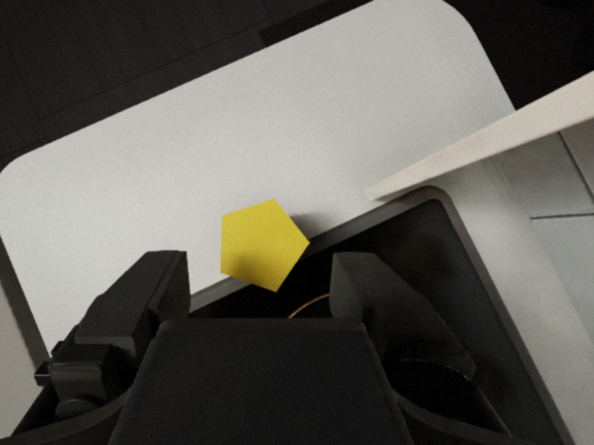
How far from the camera would you say the yellow block near (260, 232) is?
Approx. 136 mm
Need to know the nearer one: the surface at (528, 311) or the surface at (536, 92).
The surface at (528, 311)
depth from camera for the surface at (519, 419)
Approx. 184 mm
How far away from the viewer does the surface at (364, 102) sit?
Approx. 189 mm
distance from camera to the surface at (131, 206)?
Approx. 169 mm
What's the distance from my viewpoint to the surface at (12, 139)?
Approx. 673 mm
